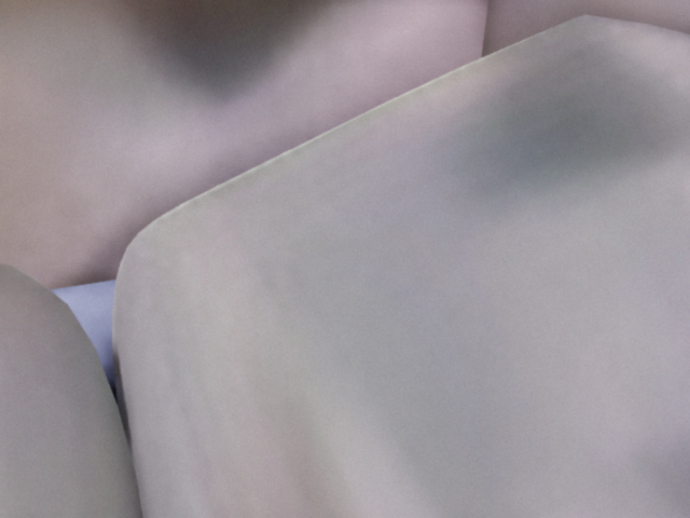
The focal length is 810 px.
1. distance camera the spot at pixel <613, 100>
~7.2 inches
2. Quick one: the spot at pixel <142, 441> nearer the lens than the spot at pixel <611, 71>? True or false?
true
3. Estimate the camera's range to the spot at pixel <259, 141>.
~10.5 inches
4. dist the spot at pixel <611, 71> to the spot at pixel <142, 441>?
~5.4 inches
